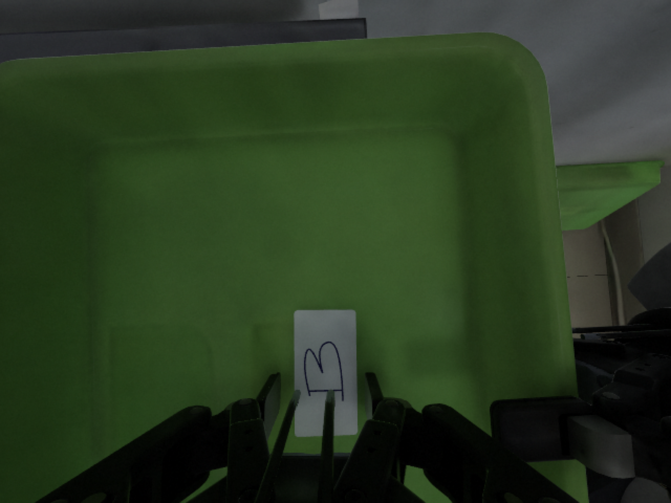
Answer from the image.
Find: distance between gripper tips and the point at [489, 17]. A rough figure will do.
0.32 metres
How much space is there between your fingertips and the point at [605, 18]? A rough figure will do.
0.39 metres
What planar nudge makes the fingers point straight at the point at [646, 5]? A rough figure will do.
0.27 metres to the right, 0.30 metres up
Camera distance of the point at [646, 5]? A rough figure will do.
0.23 metres
